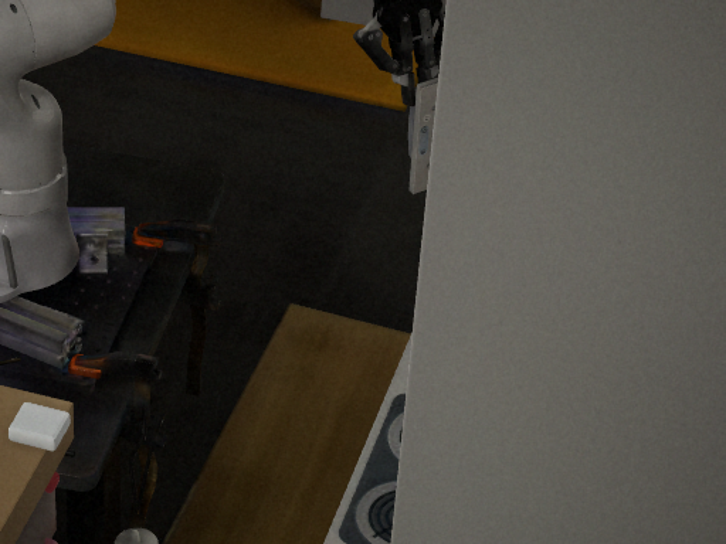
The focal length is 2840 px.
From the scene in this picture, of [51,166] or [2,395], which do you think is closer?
[2,395]

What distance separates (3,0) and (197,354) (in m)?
0.669

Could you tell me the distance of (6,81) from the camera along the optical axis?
10.514 feet

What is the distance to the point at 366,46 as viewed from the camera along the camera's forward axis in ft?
10.238

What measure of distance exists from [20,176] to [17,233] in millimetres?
77

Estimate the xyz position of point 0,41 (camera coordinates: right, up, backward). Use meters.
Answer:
(-0.404, 0.257, -3.172)

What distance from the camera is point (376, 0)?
312.4 cm

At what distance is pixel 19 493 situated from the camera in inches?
95.51

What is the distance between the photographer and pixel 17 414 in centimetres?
248.0

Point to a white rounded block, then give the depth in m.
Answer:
(37, 420), 2.475 m

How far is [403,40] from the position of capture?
3132 millimetres

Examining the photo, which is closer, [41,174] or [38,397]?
[38,397]

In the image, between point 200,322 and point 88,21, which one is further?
point 200,322

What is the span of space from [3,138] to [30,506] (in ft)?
2.924

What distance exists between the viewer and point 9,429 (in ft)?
8.094

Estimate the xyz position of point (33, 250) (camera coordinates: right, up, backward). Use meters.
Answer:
(-0.390, 0.026, -3.369)

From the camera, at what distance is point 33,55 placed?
3.205 meters

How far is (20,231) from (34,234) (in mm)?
20
